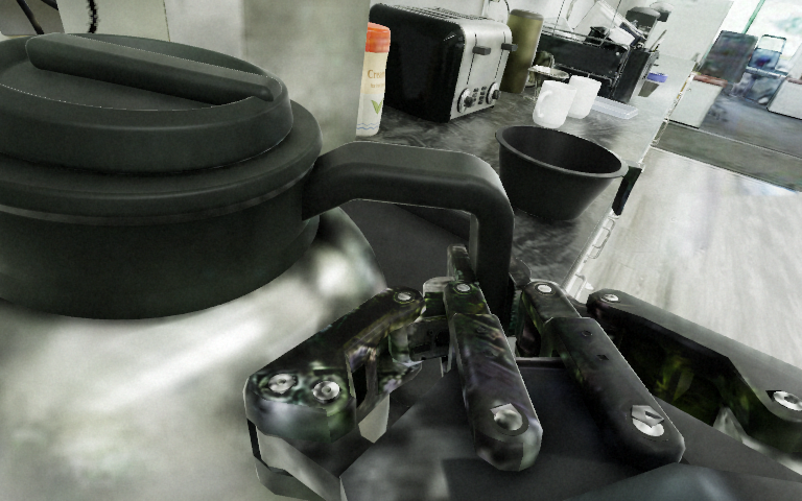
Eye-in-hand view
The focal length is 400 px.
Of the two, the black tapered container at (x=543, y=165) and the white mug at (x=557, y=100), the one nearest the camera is the black tapered container.
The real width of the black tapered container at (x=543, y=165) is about 19 centimetres.
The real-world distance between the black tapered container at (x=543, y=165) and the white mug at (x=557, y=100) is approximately 52 centimetres.
